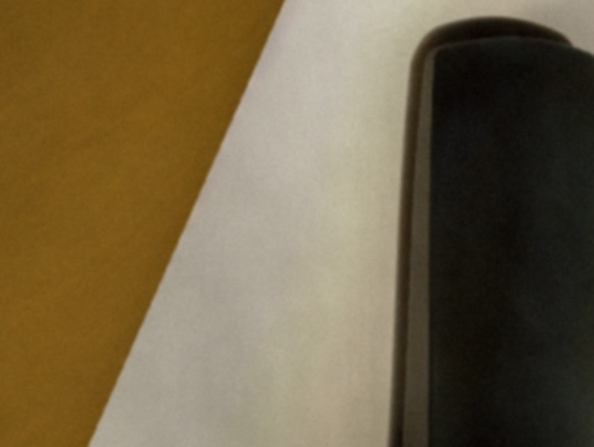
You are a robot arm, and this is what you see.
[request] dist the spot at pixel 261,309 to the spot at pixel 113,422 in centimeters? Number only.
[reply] 3.7
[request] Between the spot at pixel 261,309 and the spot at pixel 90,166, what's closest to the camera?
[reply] spot at pixel 261,309
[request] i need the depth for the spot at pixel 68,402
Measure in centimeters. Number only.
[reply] 23.7
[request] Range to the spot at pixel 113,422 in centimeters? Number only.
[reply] 18.8
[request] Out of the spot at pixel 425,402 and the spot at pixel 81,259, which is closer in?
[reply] spot at pixel 425,402
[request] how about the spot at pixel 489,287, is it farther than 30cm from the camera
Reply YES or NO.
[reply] NO
